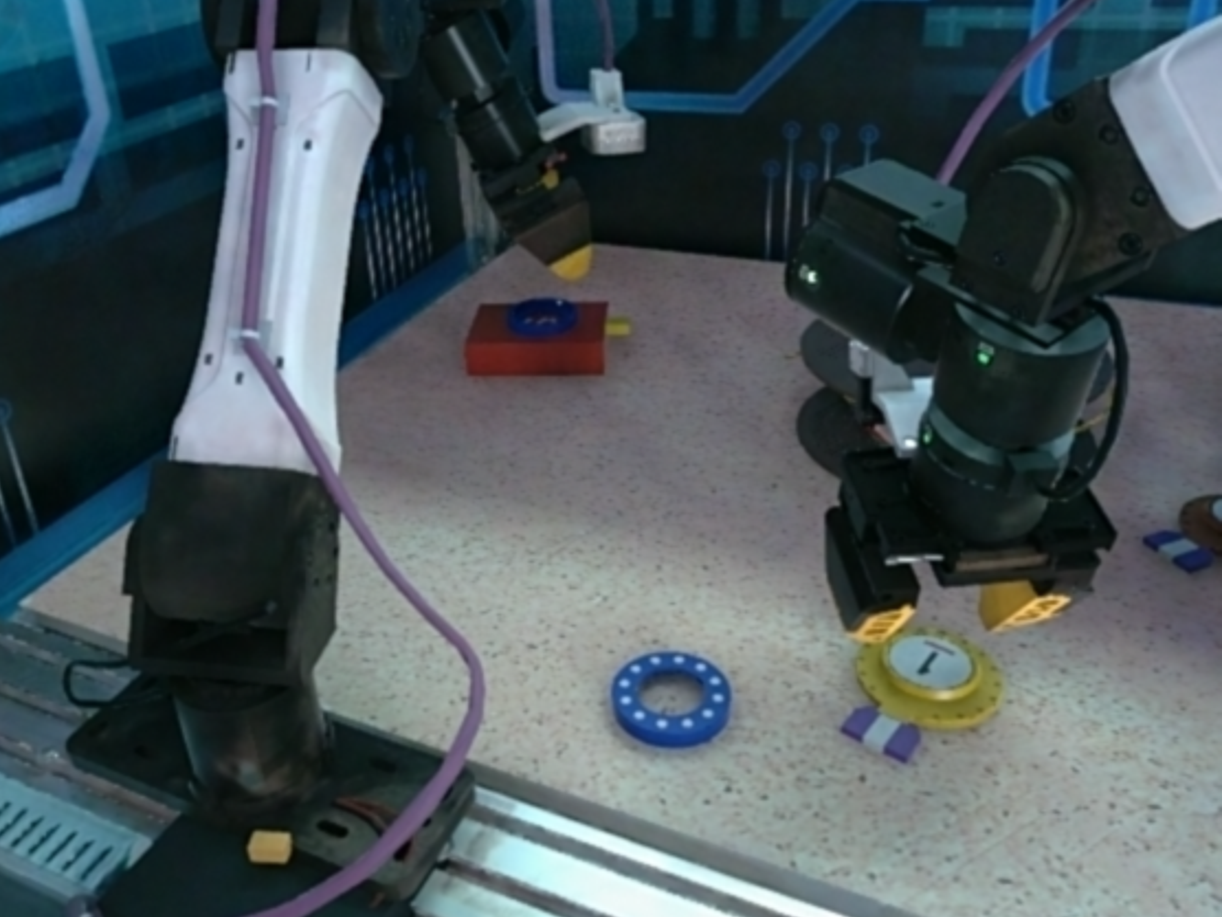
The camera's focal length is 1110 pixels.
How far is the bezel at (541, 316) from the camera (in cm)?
92.8
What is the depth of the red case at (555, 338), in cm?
92.4
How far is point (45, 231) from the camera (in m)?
0.74
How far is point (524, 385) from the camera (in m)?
0.91
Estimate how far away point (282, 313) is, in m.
0.49
